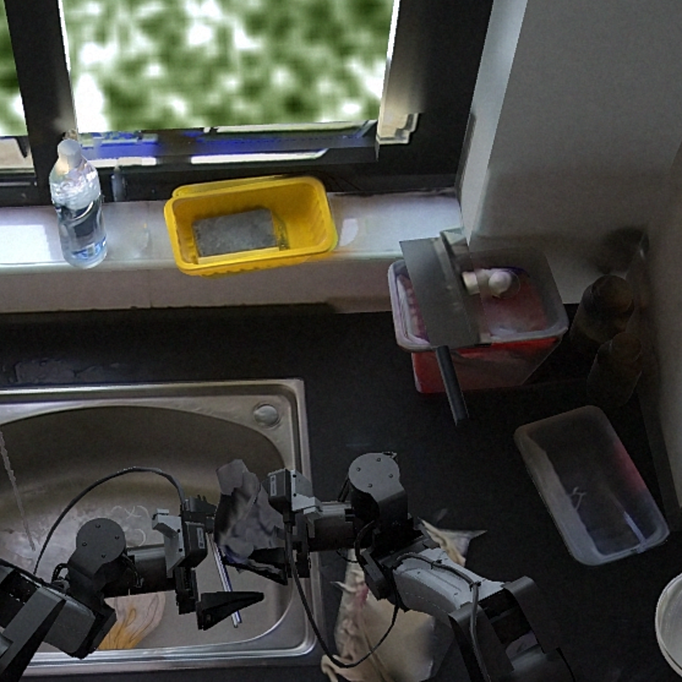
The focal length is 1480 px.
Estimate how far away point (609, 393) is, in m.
2.026
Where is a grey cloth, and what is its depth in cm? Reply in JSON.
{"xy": [250, 527], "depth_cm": 168.0}
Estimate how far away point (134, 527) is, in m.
2.176
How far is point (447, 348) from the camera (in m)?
1.874
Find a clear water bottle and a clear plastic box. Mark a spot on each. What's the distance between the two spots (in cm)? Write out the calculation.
Clear water bottle: at (82, 216), depth ≈ 190.3 cm
Clear plastic box: at (611, 508), depth ≈ 197.3 cm
Offset in the image plane ≈ 80.0 cm
Depth offset = 197.3 − 190.3 = 7.0 cm
Total distance = √(offset in the image plane² + depth offset²) = √(80.0² + 7.0²) = 80.3 cm
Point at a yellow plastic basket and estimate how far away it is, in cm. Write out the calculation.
Pixel: (293, 195)
Edges: (170, 242), (331, 213)
Size in the image = √((331 − 170)² + (242 − 213)²) = 164 px
Real size ≈ 22.1 cm
Distance = focal length × real size ÷ size in the image = 1480 × 22.1 ÷ 164 = 199.4 cm
